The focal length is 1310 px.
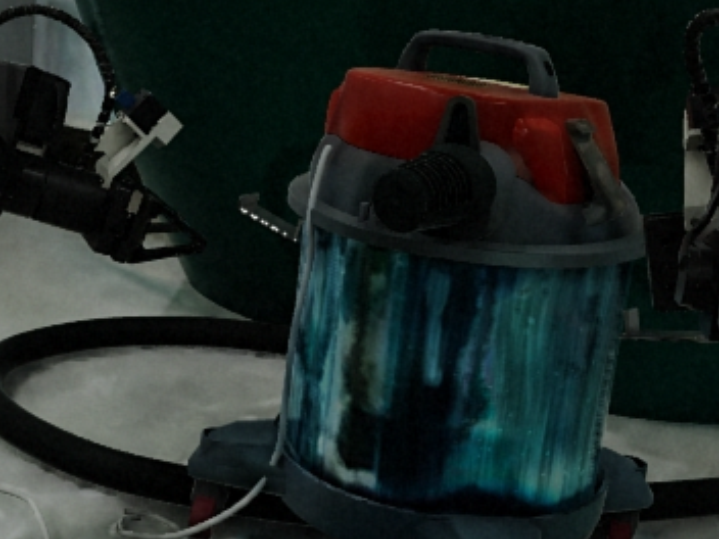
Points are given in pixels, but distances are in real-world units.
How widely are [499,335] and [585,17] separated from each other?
51.7cm

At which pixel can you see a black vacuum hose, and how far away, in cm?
(25, 433), 129.5 cm

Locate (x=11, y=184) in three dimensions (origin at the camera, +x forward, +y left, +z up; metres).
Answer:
(1.089, 0.293, 0.071)

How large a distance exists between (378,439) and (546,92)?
31.5 centimetres

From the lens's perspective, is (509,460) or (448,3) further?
(448,3)

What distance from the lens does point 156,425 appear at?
1.428 m

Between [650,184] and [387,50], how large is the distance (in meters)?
0.328

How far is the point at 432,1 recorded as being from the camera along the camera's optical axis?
1.469 meters

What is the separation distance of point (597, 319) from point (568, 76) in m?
0.438

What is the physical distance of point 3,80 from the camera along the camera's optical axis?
43.91 inches

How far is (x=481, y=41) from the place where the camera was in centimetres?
110.9

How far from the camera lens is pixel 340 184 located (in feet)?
3.550

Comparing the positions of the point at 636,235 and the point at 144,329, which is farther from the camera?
the point at 144,329

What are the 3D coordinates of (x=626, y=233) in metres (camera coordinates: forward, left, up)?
(1.095, -0.218, 0.030)

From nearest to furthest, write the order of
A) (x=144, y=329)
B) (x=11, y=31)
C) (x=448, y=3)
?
(x=448, y=3)
(x=144, y=329)
(x=11, y=31)

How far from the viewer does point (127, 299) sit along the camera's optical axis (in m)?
1.855

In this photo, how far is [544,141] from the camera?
1.038 meters

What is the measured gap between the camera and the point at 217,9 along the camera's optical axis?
156.5 centimetres
